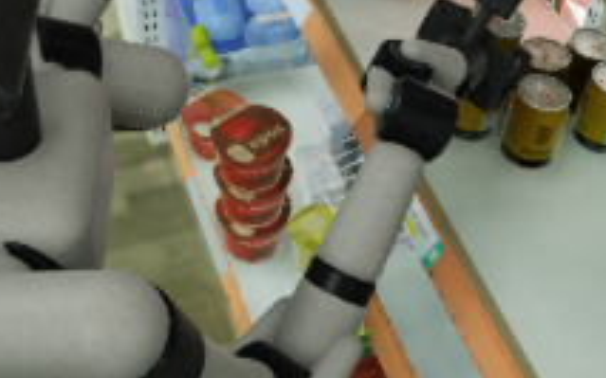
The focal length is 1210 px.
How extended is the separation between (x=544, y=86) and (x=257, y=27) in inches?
51.44

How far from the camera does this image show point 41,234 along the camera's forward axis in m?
0.919

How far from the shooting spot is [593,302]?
1.278 m

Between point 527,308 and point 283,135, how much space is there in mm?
913

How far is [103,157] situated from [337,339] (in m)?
0.262

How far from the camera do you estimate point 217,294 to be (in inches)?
96.04

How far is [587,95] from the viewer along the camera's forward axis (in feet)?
4.611

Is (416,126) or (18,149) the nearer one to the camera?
(18,149)

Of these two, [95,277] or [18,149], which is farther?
[18,149]

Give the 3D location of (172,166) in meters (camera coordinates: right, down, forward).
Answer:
(-0.290, -0.051, 2.676)

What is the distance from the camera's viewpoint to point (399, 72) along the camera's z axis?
1095 mm

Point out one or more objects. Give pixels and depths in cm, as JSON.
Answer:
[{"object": "red noodle cup", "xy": [246, 211], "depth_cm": 217.4}]

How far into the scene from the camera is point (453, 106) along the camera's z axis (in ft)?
3.507

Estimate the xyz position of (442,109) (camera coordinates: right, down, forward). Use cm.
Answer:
(12.2, -7.0, 106.3)

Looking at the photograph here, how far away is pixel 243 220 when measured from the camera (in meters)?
2.202

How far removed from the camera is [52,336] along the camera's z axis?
32.64 inches

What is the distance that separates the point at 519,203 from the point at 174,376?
0.613m
